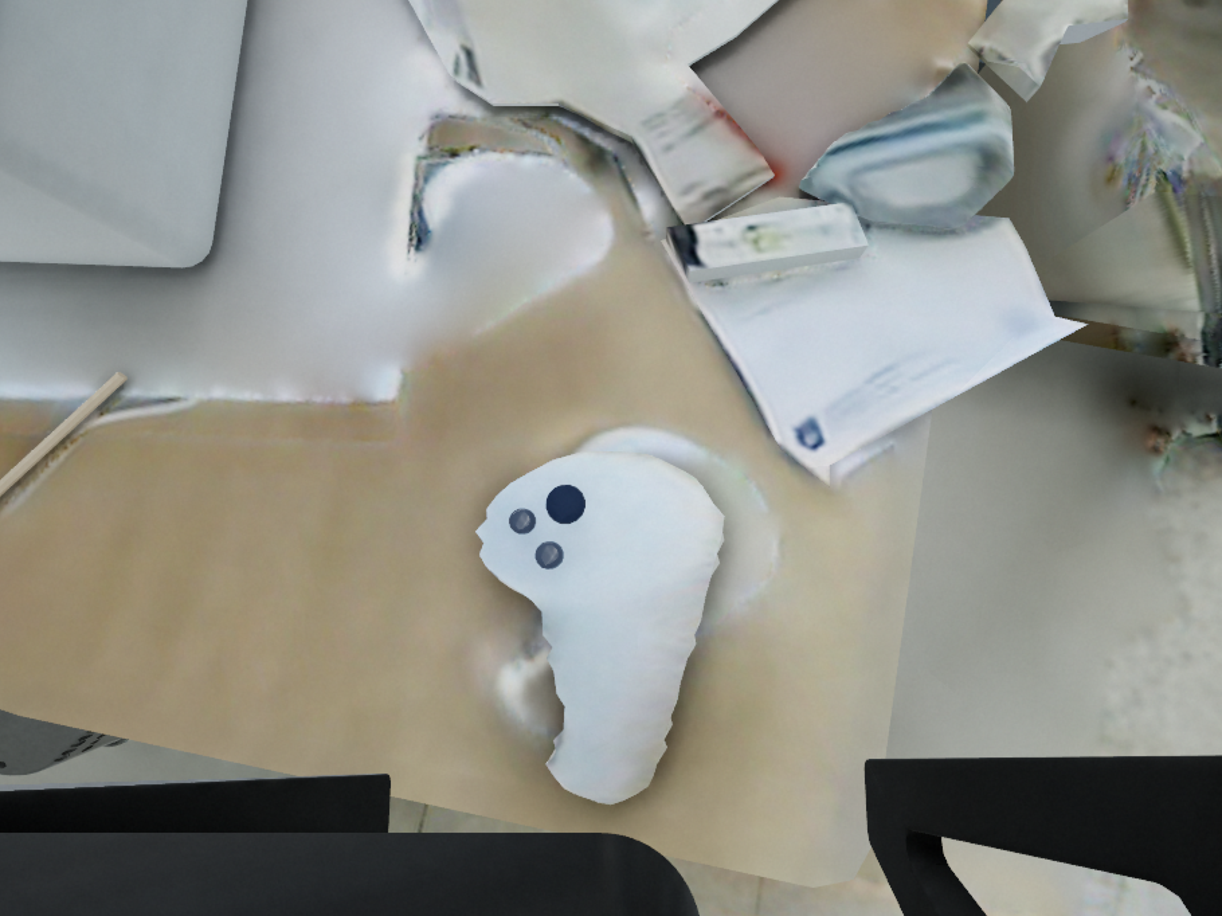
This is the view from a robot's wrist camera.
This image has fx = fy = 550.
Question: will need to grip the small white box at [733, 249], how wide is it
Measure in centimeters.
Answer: I'd estimate 2.4 centimeters.

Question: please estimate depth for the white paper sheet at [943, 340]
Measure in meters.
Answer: I'd say 0.239 meters.

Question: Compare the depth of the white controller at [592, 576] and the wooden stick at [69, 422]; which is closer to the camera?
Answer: The white controller sits closer.

